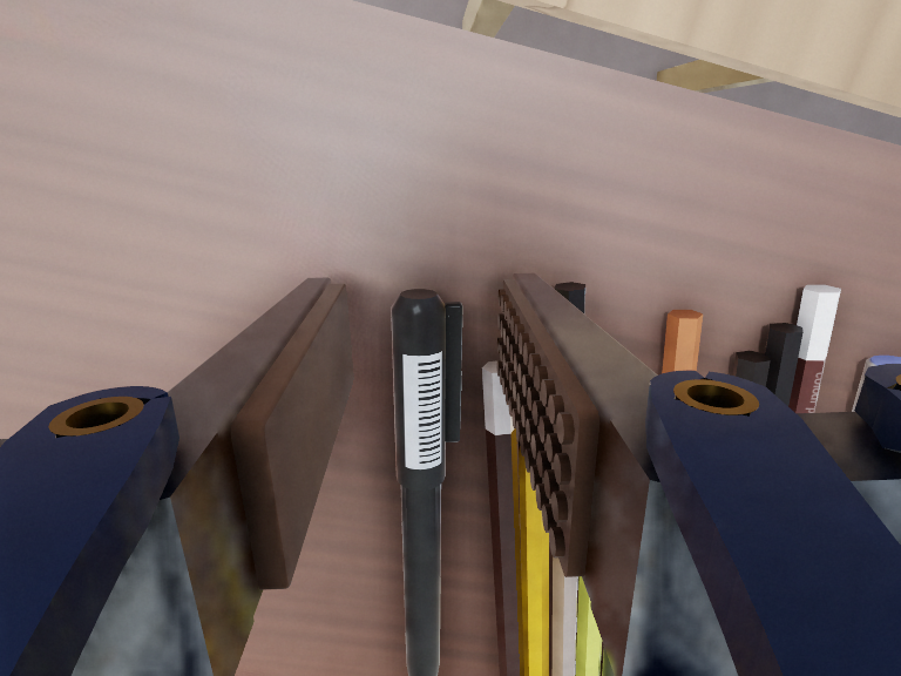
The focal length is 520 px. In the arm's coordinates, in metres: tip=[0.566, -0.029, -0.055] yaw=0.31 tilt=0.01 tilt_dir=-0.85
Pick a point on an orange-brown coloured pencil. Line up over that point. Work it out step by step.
Orange-brown coloured pencil: pixel (685, 359)
Going straight down, the gripper lands at: (424, 320)
Error right in the image ≈ 0.059 m
Error up in the image ≈ -0.013 m
Image right, in the arm's axes = (cos(yaw), sin(yaw)) = (cos(0.31), sin(0.31)) = (0.952, 0.305)
Image up, in the arm's axes = (-sin(yaw), cos(yaw)) = (-0.305, 0.952)
Move = error right · image right + error up · image up = 0.059 · (0.952, 0.305) + (-0.013) · (-0.305, 0.952) = (0.060, 0.006) m
New position = tip + move = (0.566, -0.029) + (0.060, 0.006) = (0.626, -0.023) m
Distance to move = √(0.060² + 0.006²) = 0.060 m
Lined up before moving (within 0.02 m)? 0.060 ≥ 0.02, so no
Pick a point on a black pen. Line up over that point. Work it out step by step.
Black pen: pixel (425, 528)
Going straight down, the gripper lands at: (424, 320)
Error right in the image ≈ -0.002 m
Error up in the image ≈ -0.054 m
Image right, in the arm's axes = (cos(yaw), sin(yaw)) = (cos(0.31), sin(0.31)) = (0.952, 0.305)
Image up, in the arm's axes = (-sin(yaw), cos(yaw)) = (-0.305, 0.952)
Move = error right · image right + error up · image up = -0.002 · (0.952, 0.305) + (-0.054) · (-0.305, 0.952) = (0.015, -0.052) m
New position = tip + move = (0.566, -0.029) + (0.015, -0.052) = (0.581, -0.081) m
Distance to move = √(0.015² + (-0.052)²) = 0.054 m
Lined up before moving (within 0.02 m)? 0.054 ≥ 0.02, so no
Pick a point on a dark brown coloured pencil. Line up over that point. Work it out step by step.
Dark brown coloured pencil: pixel (506, 513)
Going straight down, the gripper lands at: (424, 320)
Error right in the image ≈ 0.019 m
Error up in the image ≈ -0.053 m
Image right, in the arm's axes = (cos(yaw), sin(yaw)) = (cos(0.31), sin(0.31)) = (0.952, 0.305)
Image up, in the arm's axes = (-sin(yaw), cos(yaw)) = (-0.305, 0.952)
Move = error right · image right + error up · image up = 0.019 · (0.952, 0.305) + (-0.053) · (-0.305, 0.952) = (0.034, -0.045) m
New position = tip + move = (0.566, -0.029) + (0.034, -0.045) = (0.600, -0.074) m
Distance to move = √(0.034² + (-0.045)²) = 0.056 m
Lined up before moving (within 0.02 m)? 0.056 ≥ 0.02, so no
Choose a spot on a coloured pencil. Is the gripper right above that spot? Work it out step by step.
Coloured pencil: pixel (783, 346)
Going straight down, the gripper lands at: (424, 320)
Error right in the image ≈ 0.081 m
Error up in the image ≈ -0.010 m
Image right, in the arm's axes = (cos(yaw), sin(yaw)) = (cos(0.31), sin(0.31)) = (0.952, 0.305)
Image up, in the arm's axes = (-sin(yaw), cos(yaw)) = (-0.305, 0.952)
Move = error right · image right + error up · image up = 0.081 · (0.952, 0.305) + (-0.010) · (-0.305, 0.952) = (0.080, 0.015) m
New position = tip + move = (0.566, -0.029) + (0.080, 0.015) = (0.646, -0.014) m
Distance to move = √(0.080² + 0.015²) = 0.081 m
Lined up (within 0.02 m)? 0.081 ≥ 0.02, so no
